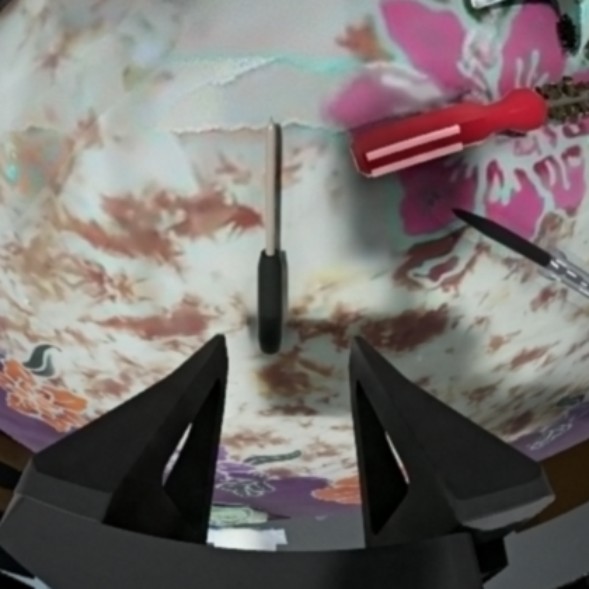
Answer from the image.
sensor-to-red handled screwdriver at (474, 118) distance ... 3 inches
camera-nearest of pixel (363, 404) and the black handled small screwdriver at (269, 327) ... pixel (363, 404)
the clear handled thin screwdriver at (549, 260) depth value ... 4 inches
